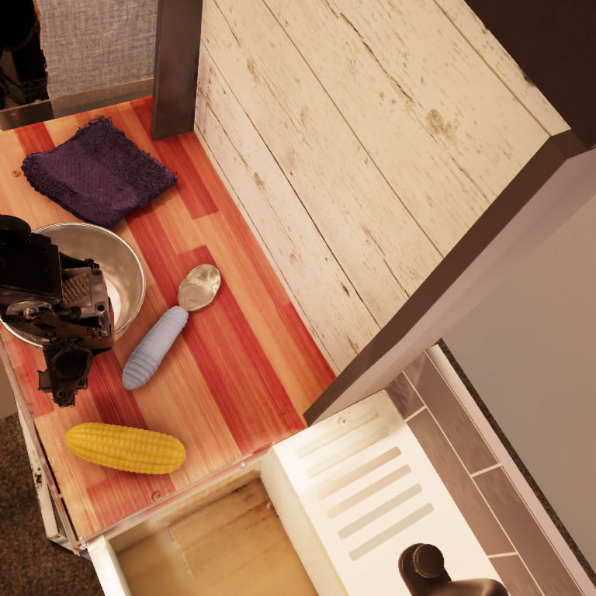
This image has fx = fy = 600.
Which is closer to the camera if you compare the spot at column 584, row 116 and the spot at column 194, row 446? Going with the spot at column 584, row 116.
Tell me how much more distant the spot at column 216, row 296 is than the spot at column 133, row 461. In m, please. Around 0.105 m, I think.
Roughly how far is the spot at column 584, row 116 from the spoon near column 150, row 358 in the actual scene? In m, please. 0.376 m
What's the depth to the spoon near column 150, row 358? In m, please. Estimated at 0.493 m.
Find the real distance, not the image one, between the spot at column 535, row 25 and the spot at column 194, row 446. In m, please. It comes to 0.386 m.
whether the spot at column 209, row 569 is farther from the viewer than the spot at column 535, row 25
Yes or no? Yes.
